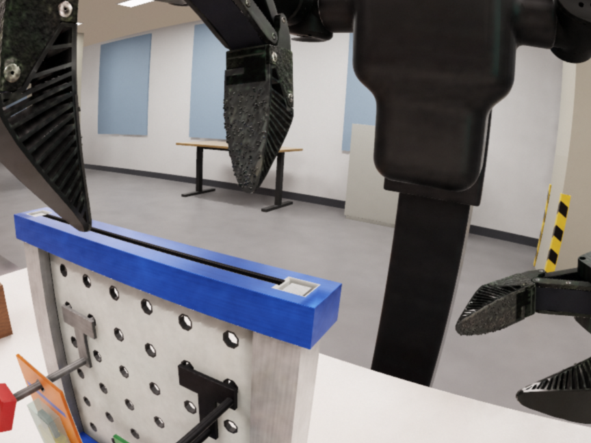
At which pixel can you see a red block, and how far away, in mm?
(7, 400), 161 mm

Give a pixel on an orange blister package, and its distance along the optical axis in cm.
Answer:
[48, 411], 19.2 cm

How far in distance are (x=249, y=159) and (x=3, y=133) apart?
0.13 metres

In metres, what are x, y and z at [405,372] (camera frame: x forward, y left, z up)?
(0.865, -0.254, -0.343)

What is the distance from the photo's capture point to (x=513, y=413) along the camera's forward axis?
0.39 m

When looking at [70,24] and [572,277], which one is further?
[572,277]

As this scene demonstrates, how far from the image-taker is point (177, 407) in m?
0.19

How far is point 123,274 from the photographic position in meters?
0.17

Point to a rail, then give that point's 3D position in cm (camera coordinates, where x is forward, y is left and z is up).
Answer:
(207, 274), at (15.0, 3.3, -2.0)

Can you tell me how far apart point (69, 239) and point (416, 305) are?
762mm

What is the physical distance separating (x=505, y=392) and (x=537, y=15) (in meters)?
1.70

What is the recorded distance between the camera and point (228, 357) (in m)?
0.17

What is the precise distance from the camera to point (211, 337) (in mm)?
167

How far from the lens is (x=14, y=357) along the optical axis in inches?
16.16

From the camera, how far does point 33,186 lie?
10.8 cm

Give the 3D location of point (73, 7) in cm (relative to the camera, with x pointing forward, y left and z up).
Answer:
(9.5, 6.4, 6.4)

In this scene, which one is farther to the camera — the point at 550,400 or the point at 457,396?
the point at 457,396

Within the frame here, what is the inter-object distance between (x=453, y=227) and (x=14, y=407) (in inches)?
30.03

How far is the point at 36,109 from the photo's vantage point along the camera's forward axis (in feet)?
0.32

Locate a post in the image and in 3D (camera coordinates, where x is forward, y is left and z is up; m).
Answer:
(283, 393), at (0.145, 0.004, -0.066)

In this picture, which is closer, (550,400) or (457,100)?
(550,400)
